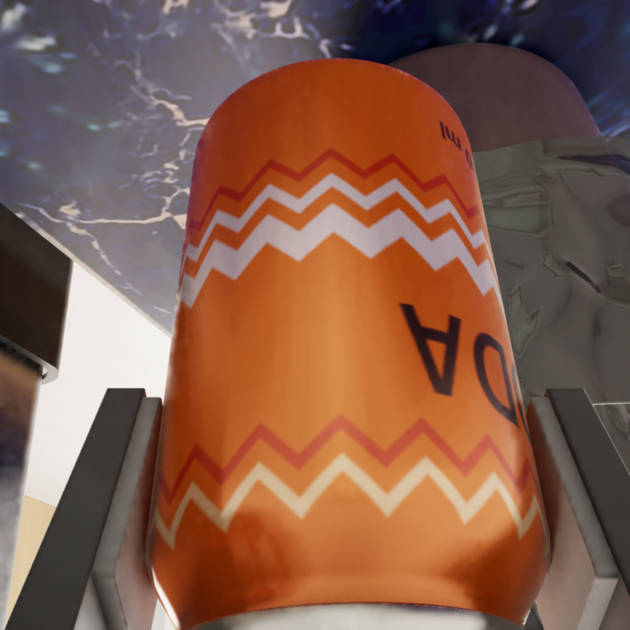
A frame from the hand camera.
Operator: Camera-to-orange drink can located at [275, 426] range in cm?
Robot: 9.9 centimetres
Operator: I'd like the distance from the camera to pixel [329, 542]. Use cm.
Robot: 9.1 centimetres
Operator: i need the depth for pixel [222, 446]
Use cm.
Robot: 10.1 centimetres
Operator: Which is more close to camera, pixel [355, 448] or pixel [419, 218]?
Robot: Pixel [355, 448]
